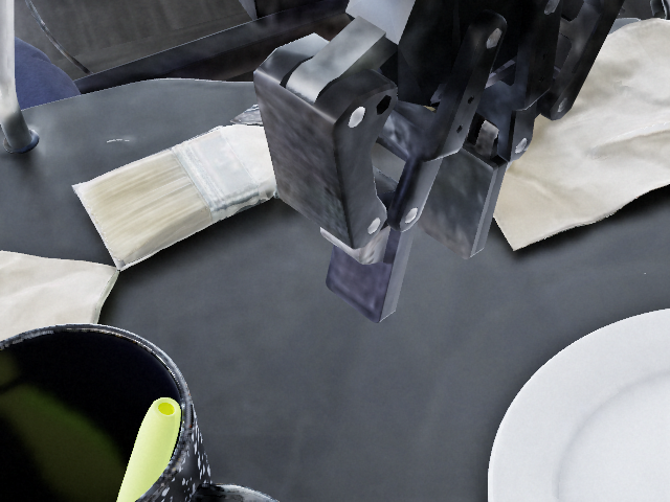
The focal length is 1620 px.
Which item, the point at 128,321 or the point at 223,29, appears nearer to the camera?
the point at 128,321

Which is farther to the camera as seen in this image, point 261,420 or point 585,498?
point 261,420

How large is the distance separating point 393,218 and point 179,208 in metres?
0.347

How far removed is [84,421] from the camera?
0.562 m

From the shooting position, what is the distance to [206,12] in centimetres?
203.9

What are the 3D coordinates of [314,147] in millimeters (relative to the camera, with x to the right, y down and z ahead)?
(-5, -25, 391)

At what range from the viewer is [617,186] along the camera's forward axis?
76.4 cm

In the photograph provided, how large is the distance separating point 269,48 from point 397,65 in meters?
1.517

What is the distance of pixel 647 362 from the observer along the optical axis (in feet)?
2.251

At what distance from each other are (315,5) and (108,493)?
55.49 inches

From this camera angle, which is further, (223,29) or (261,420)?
(223,29)

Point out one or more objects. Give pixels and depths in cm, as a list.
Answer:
- paint brush [176, 210]: 76.9 cm

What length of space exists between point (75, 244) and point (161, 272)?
0.160 feet

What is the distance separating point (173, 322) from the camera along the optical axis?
738 millimetres

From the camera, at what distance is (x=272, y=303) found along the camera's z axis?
0.740m

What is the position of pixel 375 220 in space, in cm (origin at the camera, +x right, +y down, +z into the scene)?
(1.0, -0.8, 42.1)

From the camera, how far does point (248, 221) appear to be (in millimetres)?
779

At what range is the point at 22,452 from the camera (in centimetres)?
55.9
